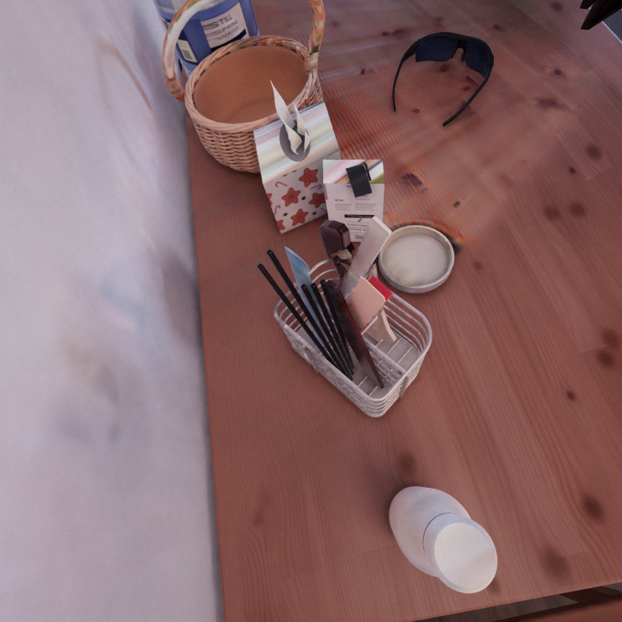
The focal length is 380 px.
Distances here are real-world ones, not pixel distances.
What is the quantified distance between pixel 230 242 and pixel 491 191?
0.398m

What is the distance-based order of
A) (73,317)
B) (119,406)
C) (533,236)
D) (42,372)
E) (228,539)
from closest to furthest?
(42,372), (73,317), (119,406), (228,539), (533,236)

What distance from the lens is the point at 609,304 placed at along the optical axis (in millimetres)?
466

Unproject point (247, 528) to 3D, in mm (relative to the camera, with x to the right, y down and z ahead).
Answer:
(-71, 243, 423)

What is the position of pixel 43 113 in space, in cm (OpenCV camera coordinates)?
(-22.3, -16.5, 31.5)

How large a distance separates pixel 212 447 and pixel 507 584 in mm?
341

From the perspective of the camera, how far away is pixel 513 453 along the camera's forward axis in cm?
41.5

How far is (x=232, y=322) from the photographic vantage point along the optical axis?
531 millimetres

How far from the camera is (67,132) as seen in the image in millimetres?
344

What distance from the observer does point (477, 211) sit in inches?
21.50

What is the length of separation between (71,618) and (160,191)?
0.473 metres

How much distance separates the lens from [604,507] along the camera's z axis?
384 mm

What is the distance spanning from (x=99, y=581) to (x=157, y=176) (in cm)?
47.4

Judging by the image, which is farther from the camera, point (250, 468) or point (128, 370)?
point (250, 468)

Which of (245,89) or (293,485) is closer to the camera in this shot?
(293,485)

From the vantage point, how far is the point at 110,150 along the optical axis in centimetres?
41.7

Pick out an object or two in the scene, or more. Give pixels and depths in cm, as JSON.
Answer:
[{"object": "round dish", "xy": [427, 250], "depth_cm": 52.5}, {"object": "black chopstick", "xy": [315, 287], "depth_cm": 30.0}, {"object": "sunglasses", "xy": [439, 45], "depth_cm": 66.4}]

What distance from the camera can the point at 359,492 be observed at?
1.383 ft
